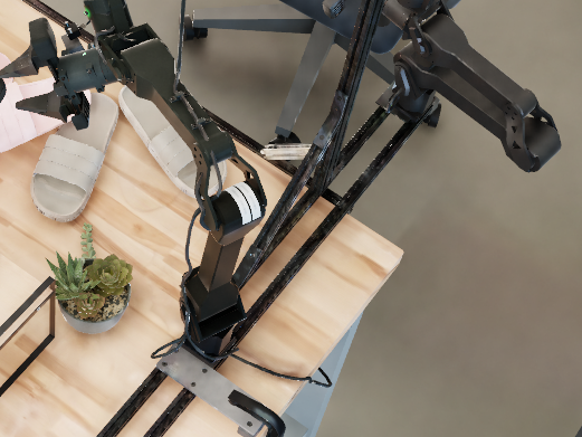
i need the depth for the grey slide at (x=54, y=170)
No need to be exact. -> Roughly 8 feet.
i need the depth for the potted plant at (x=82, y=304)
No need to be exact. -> Roughly 7 feet.
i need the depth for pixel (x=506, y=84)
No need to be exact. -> Roughly 8 feet.
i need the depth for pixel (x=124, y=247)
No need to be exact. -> Roughly 8 feet.
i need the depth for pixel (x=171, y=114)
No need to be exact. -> Roughly 7 feet.
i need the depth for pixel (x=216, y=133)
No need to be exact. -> Roughly 7 feet.
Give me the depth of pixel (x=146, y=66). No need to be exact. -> Roughly 7 feet.
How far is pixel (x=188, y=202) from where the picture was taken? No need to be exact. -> Roughly 8 feet.
